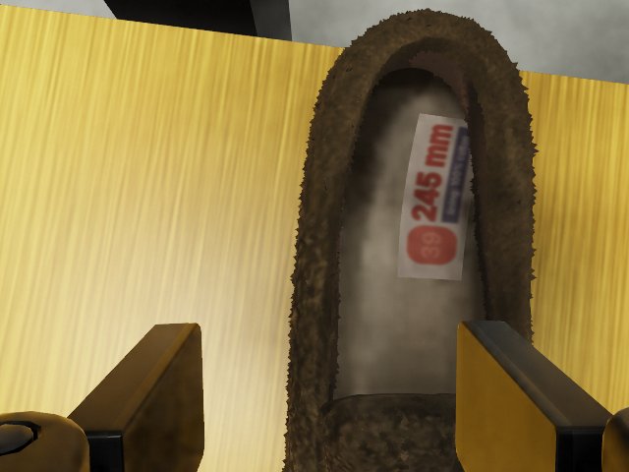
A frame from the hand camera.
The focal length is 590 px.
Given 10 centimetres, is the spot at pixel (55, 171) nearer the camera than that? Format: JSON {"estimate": false}
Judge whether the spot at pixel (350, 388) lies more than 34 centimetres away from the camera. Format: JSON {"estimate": false}
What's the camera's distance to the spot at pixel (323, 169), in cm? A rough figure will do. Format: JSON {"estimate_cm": 18}
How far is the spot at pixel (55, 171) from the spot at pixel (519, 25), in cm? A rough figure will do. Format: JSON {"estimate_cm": 97}
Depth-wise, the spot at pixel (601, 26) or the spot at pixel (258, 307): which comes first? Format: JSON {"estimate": "spot at pixel (258, 307)"}
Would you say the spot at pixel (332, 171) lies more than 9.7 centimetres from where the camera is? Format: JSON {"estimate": true}
